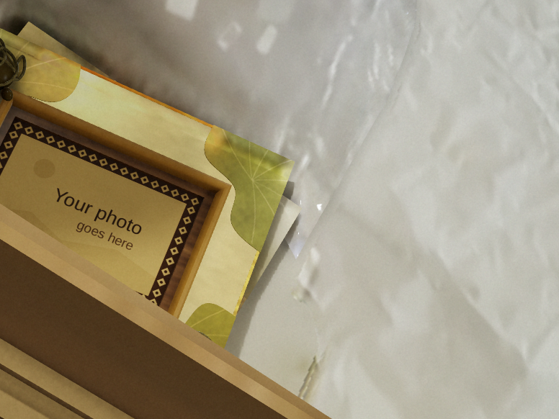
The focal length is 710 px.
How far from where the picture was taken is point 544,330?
564mm

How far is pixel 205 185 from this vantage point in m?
0.46

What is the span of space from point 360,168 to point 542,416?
0.782 feet

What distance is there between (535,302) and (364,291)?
14.4cm

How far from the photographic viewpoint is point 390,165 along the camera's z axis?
21.42 inches

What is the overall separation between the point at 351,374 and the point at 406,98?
21.4 centimetres

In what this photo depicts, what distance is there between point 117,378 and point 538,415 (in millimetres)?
395

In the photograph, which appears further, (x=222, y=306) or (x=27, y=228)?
(x=222, y=306)

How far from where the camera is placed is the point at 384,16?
1.763 ft

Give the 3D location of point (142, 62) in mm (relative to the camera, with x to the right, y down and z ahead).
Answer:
(-94, -101, 485)

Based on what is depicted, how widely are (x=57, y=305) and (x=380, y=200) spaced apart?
0.34 meters

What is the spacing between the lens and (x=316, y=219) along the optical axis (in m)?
0.52

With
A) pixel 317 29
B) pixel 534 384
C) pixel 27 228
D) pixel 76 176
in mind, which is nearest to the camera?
pixel 27 228

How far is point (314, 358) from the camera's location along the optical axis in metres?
0.51

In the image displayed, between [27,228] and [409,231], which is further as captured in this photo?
[409,231]

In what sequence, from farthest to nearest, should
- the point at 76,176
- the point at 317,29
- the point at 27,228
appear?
1. the point at 317,29
2. the point at 76,176
3. the point at 27,228

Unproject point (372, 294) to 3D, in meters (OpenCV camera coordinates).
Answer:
(0.069, 0.064, 0.529)

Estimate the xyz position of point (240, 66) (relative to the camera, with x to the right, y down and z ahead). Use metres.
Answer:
(-0.028, -0.101, 0.500)

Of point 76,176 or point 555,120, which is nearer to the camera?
point 76,176

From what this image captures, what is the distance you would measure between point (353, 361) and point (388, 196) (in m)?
0.13

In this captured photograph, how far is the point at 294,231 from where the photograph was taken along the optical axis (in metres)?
0.51

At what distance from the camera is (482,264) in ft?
1.82

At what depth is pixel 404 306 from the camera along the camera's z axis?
53.5cm
